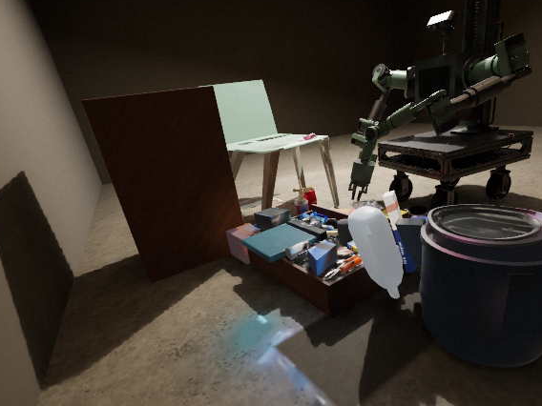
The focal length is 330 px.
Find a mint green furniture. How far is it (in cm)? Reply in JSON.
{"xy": [241, 119], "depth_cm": 224.2}
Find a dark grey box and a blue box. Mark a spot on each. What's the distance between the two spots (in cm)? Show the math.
Dark grey box: pixel (263, 218), depth ≈ 149.7 cm
Blue box: pixel (318, 257), depth ≈ 108.0 cm
Offset in the image plane ≈ 28.1 cm
Depth offset = 149.7 − 108.0 = 41.7 cm
Total distance = √(offset in the image plane² + depth offset²) = √(28.1² + 41.7²) = 50.3 cm
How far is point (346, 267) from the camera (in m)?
1.088
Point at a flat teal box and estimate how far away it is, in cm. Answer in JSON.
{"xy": [279, 238], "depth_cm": 134.8}
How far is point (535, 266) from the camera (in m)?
0.674
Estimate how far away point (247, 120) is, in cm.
226.4
